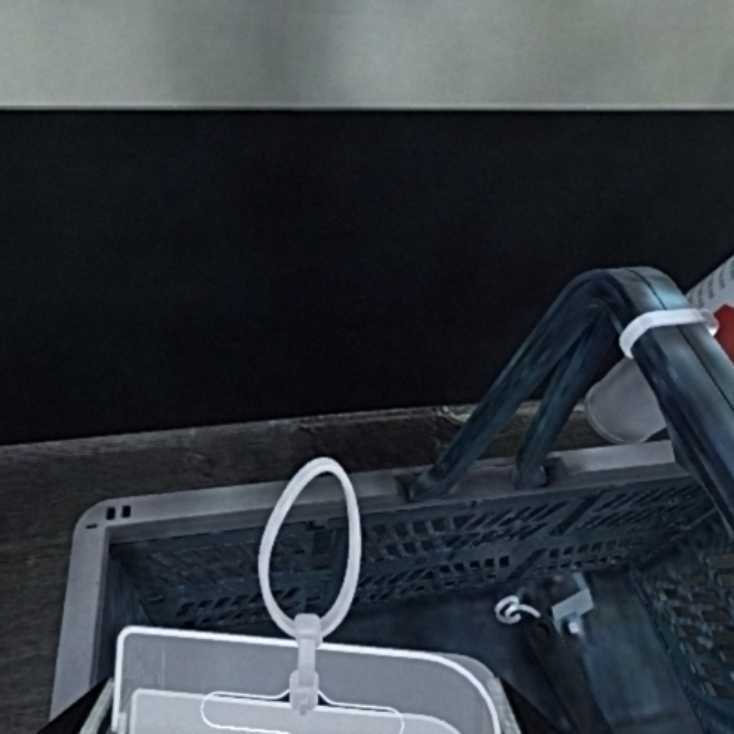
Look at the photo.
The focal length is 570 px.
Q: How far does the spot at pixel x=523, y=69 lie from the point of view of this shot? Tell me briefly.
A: The depth is 0.17 m.
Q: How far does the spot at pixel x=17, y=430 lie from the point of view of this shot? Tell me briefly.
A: The depth is 0.35 m.
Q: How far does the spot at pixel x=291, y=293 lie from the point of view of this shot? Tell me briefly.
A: The depth is 0.30 m.
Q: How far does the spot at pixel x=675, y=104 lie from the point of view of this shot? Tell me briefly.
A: The depth is 0.19 m.
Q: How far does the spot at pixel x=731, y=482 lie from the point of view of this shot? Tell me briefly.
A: The depth is 0.11 m.
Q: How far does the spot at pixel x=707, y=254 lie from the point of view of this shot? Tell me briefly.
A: The depth is 0.34 m.
